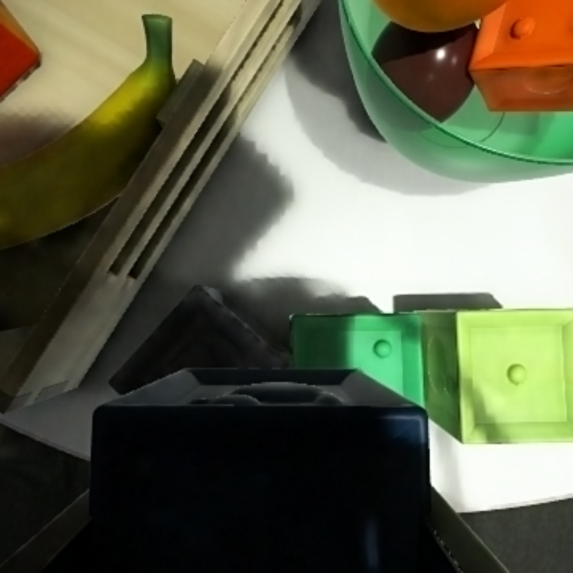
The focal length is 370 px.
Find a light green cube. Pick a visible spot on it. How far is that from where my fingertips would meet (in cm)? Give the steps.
Where the fingertips would meet: pixel (266, 527), depth ≈ 7.3 cm
Light green cube: pixel (540, 355), depth ≈ 15.3 cm
Forward = object depth - fingertip depth = 15.3 - 7.3 = 8.0 cm
Right of the fingertips ≈ 11.0 cm
Down from the fingertips ≈ -1.9 cm
Distance = sqrt(forward^2 + right^2 + down^2) = sqrt(8.0^2 + 11.0^2 + (-1.9)^2) = 13.7 cm
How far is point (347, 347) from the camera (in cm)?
15.4
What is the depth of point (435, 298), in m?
0.204
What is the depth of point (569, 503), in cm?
91.4
